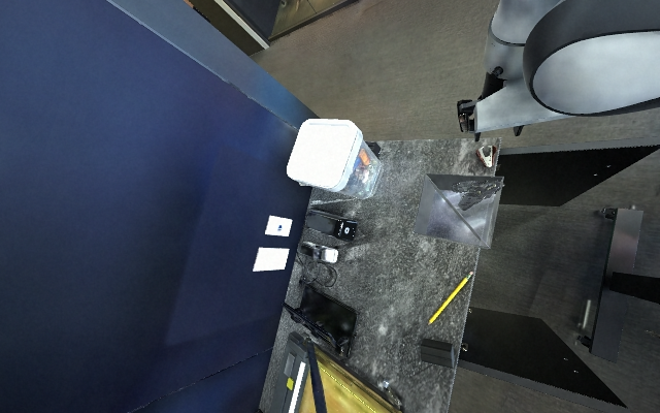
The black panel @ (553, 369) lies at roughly 54 cm from the camera.
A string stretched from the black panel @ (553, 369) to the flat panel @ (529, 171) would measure 55 cm.
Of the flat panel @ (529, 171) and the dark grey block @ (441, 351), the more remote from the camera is the flat panel.
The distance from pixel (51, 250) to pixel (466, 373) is 171 cm.
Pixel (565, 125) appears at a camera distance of 113 cm.
